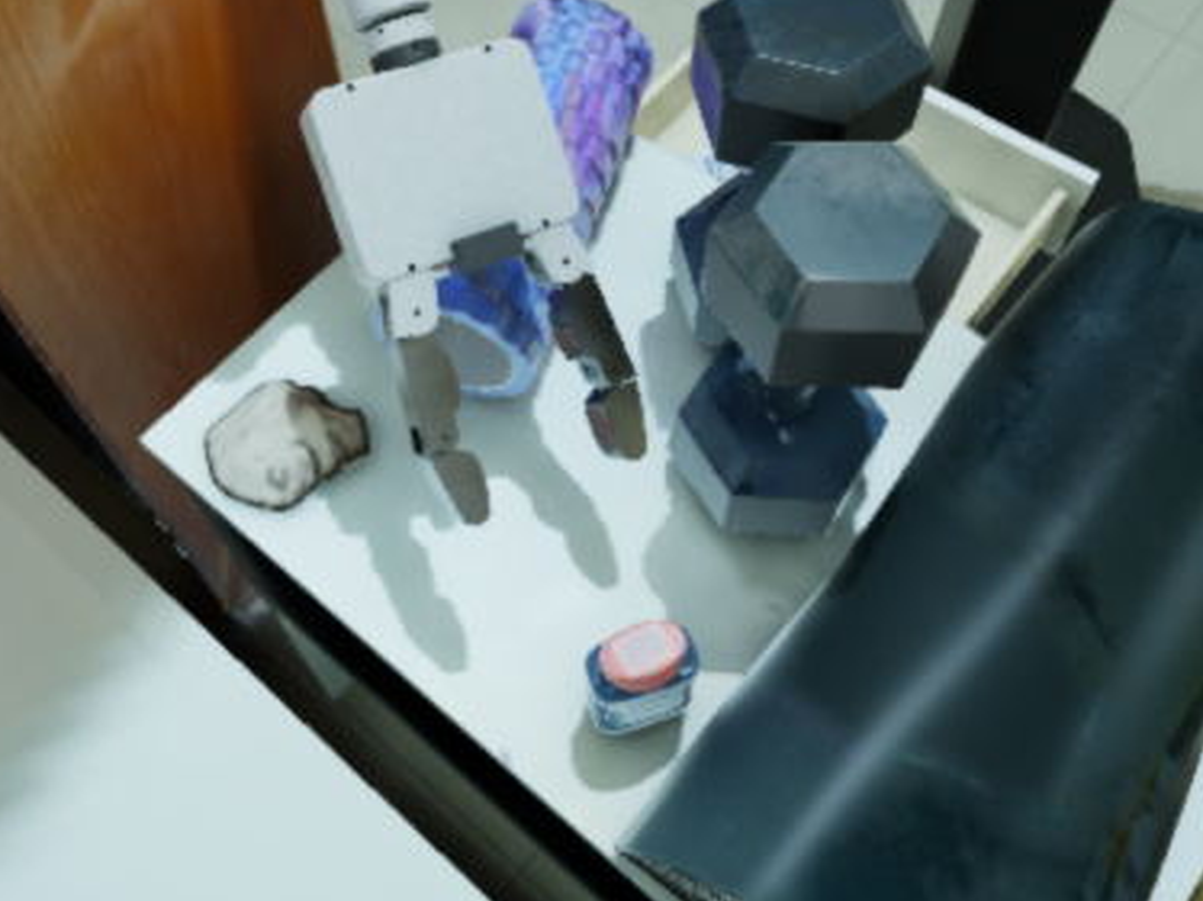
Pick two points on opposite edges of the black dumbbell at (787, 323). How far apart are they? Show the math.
Real span ≈ 13.0 cm
Edges: (701, 281), (905, 382)
Span in the image = √((905 - 701)² + (382 - 281)²) = 228 px
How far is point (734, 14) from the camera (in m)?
0.764
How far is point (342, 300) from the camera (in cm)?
107.0
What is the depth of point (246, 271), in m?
1.314
